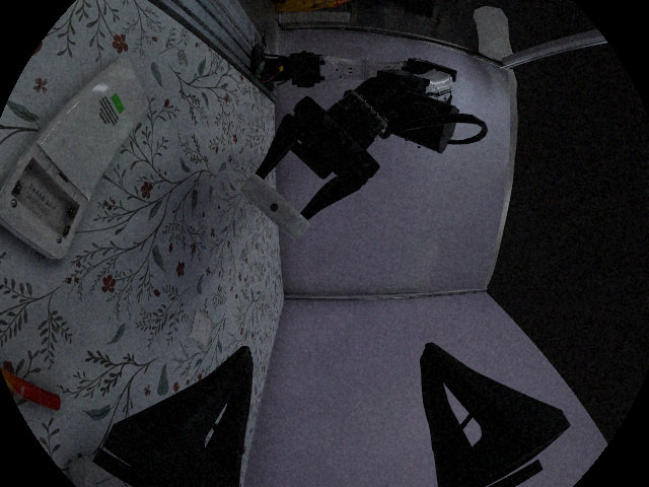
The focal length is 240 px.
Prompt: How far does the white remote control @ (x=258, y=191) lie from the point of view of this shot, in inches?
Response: I'd estimate 5.8 in.

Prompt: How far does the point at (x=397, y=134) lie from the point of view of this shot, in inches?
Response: I'd estimate 9.5 in.

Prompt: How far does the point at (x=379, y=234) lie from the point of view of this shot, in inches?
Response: I'd estimate 34.0 in.

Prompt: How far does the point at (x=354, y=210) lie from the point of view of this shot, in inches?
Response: I'd estimate 32.7 in.

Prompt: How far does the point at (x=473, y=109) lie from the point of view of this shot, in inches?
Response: I'd estimate 26.9 in.

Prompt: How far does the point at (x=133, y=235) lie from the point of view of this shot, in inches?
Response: I'd estimate 6.0 in.

